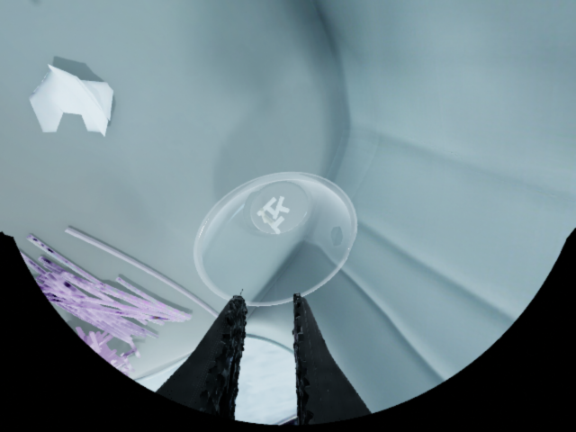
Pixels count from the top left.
I need to know which of pixel [188, 364] and the long thin rod @ [154, 274] is farther from the camera.
the long thin rod @ [154, 274]

Distance, pixel [72, 337] to the white paper scrap @ [66, 88] in centimetres?
roughly 17.1 cm

What's the as-the-crow-flies distance from the clear bowl @ [224, 239] to pixel [188, 364] in centimetres?
roughly 12.5 cm

Under 9.7 cm from the camera, the white paper scrap @ [66, 88]? True or false?
false

If I'm looking through this camera, how far away is pixel [72, 337] in centimetres?
roughly 1.3 cm

Where along the depth axis is the clear bowl @ [224, 239], counting from the camera in centimetres?
roughly 19.4 cm

Depth reading at pixel [311, 396] in centimetres?
roughly 6.3 cm

What distance is there between pixel [70, 94] and pixel [311, 396] in centimetres?
roughly 17.1 cm

